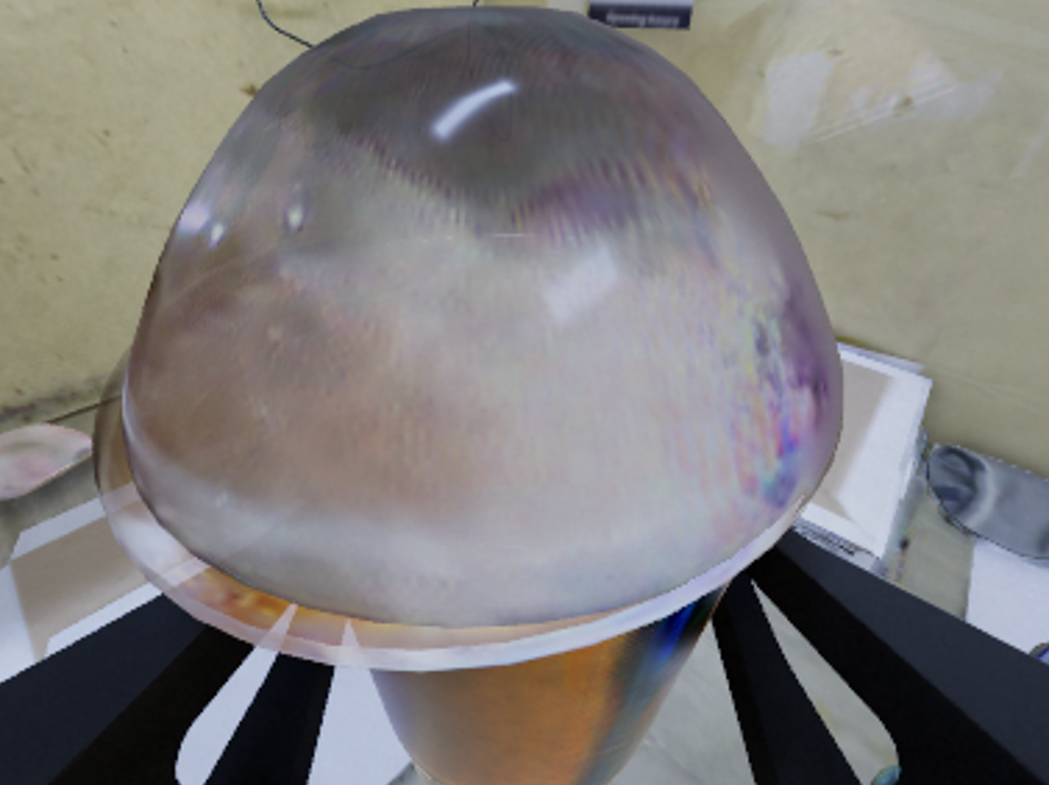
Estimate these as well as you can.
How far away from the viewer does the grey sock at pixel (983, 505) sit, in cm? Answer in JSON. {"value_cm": 35.7}
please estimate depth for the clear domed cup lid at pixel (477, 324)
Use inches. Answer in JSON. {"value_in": 1.4}
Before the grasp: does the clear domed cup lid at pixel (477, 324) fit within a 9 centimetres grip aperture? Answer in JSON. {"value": true}
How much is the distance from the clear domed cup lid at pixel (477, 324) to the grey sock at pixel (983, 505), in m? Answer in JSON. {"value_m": 0.462}
